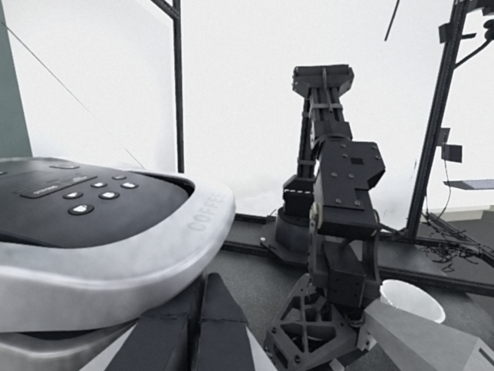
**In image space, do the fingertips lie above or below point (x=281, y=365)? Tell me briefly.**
In the image, the fingertips are above point (x=281, y=365).

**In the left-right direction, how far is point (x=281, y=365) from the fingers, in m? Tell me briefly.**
Something like 0.061 m right.

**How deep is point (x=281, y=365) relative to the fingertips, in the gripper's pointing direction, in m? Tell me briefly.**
0.062 m from the fingertips.

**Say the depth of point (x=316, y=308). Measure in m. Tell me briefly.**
0.212 m from the camera.

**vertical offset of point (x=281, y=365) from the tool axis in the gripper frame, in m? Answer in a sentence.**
Shift 0.170 m down.

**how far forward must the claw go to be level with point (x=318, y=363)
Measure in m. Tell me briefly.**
Around 0.055 m to go.

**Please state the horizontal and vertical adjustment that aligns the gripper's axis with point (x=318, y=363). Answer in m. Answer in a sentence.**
Go 0.090 m right and 0.155 m down.

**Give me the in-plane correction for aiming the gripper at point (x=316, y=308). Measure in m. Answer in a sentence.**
I'd say 0.102 m right and 0.138 m down.

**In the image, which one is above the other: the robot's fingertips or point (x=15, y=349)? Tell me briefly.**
The robot's fingertips appear above point (x=15, y=349) in the image.

